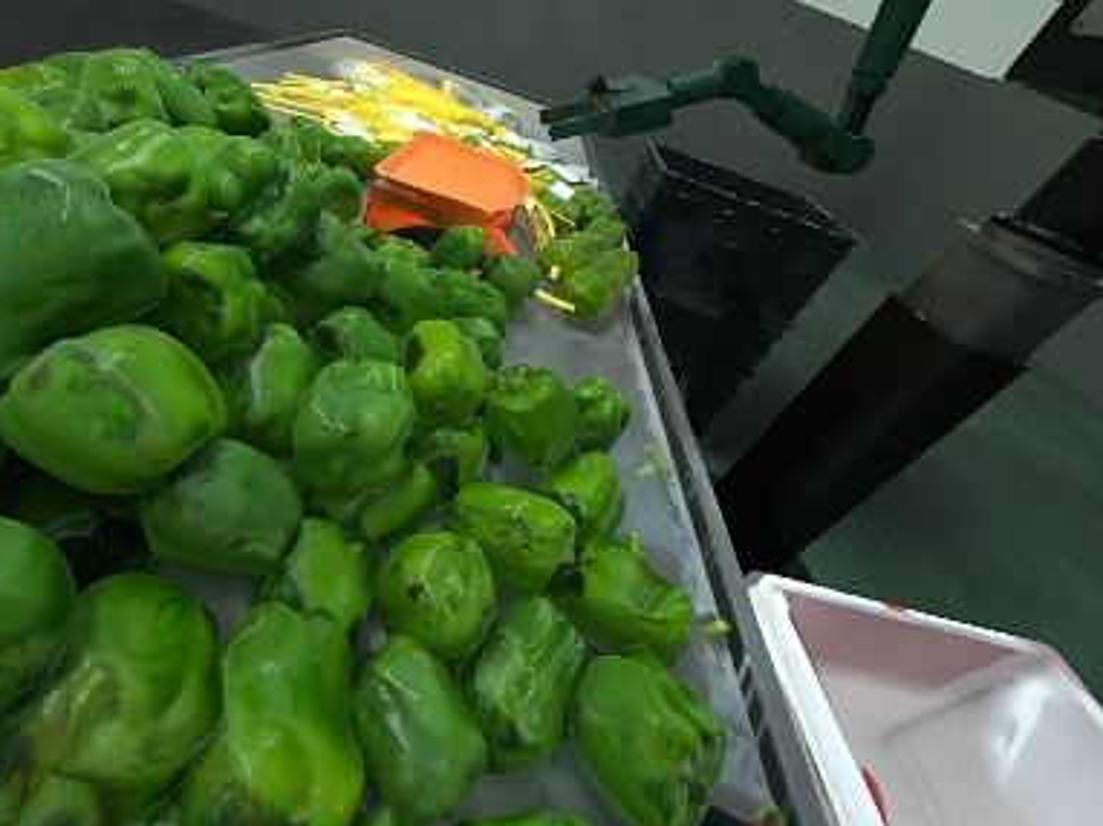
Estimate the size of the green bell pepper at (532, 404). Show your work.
Real span ≈ 9.5 cm
Endpoints: (532, 366), (532, 470)
Span in pixels = 470 - 366 = 104 px
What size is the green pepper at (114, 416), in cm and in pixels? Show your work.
Real span ≈ 8.2 cm
Endpoints: (58, 341), (161, 479)
Span in pixels = √((161 - 58)² + (479 - 341)²) = 172 px
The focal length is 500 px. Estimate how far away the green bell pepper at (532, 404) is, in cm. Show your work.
Depth = focal length · real span / span in pixels = 500 · 9.5 / 104 = 45.7 cm
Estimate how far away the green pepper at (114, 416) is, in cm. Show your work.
Depth = focal length · real span / span in pixels = 500 · 8.2 / 172 = 23.8 cm
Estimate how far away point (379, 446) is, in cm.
33.4
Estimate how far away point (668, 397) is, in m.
0.662
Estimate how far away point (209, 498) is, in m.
0.263
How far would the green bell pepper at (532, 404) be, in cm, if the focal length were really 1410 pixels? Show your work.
Depth = focal length · real span / span in pixels = 1410 · 9.5 / 104 = 128.8 cm
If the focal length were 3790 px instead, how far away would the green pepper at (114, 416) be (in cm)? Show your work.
Depth = focal length · real span / span in pixels = 3790 · 8.2 / 172 = 180.7 cm
